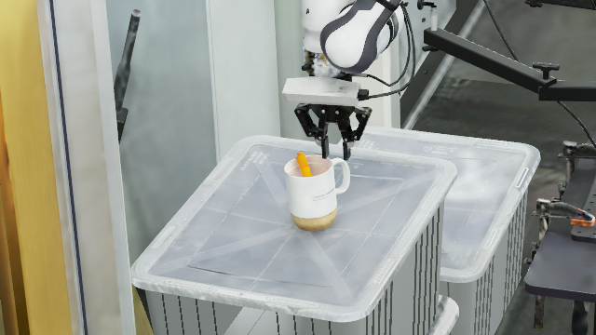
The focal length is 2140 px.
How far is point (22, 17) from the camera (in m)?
3.304
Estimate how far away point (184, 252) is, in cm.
383.4
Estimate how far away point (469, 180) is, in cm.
464.6
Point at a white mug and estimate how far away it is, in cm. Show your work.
Location: (306, 202)
Edges: (317, 155), (317, 230)
Apparent size = 230 - 155 = 75 px
Real size ≈ 13.7 cm
Distance = focal length * real size / apparent size = 2140 * 13.7 / 75 = 390.9 cm
